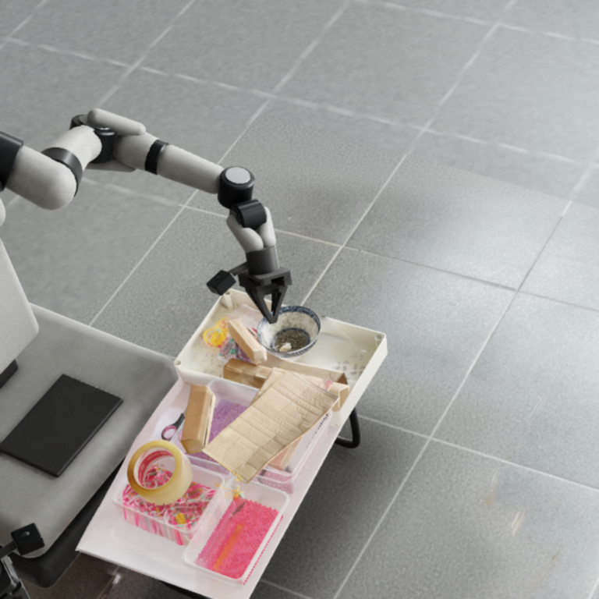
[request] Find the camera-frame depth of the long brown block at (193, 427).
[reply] 274 centimeters.
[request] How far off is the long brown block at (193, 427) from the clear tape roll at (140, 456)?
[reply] 10 centimeters.
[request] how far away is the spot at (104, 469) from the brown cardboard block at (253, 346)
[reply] 35 centimeters.
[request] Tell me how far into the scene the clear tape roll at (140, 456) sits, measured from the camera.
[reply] 271 centimeters.
